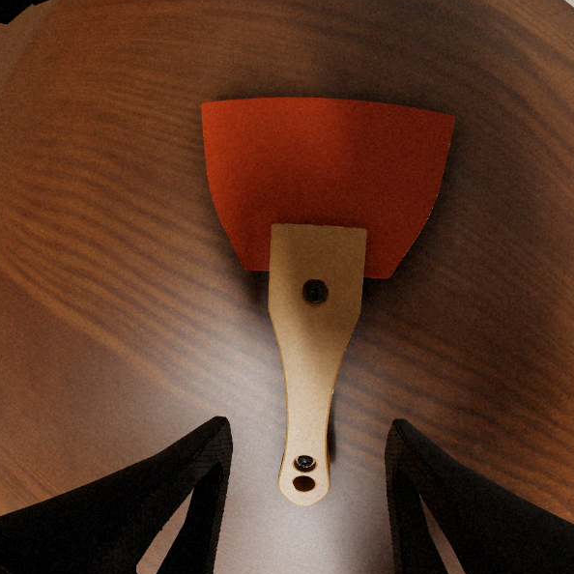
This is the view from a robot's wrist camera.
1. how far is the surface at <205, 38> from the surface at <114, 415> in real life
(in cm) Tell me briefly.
I get 21.1 centimeters.
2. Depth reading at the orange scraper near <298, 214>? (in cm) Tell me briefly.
Approximately 11.1 centimeters.
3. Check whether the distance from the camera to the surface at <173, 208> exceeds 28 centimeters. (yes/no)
No
